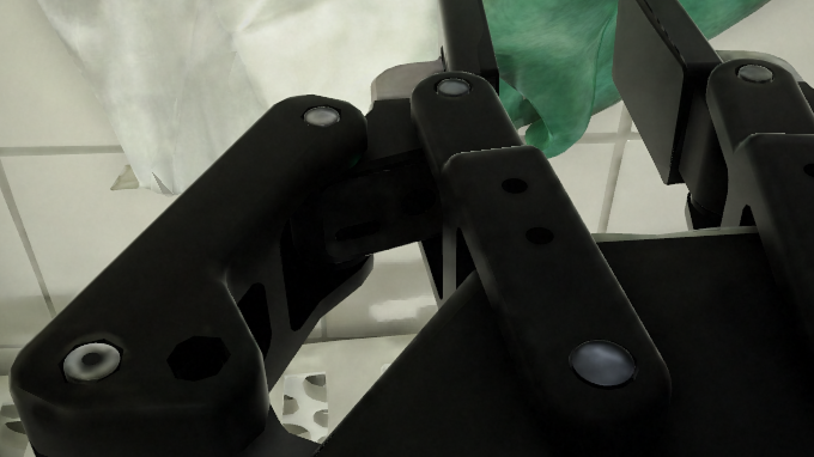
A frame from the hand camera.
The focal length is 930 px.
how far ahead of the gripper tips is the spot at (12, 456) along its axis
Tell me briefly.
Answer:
12.9 centimetres forward.
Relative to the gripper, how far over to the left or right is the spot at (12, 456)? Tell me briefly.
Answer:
Around 20.2 centimetres left.
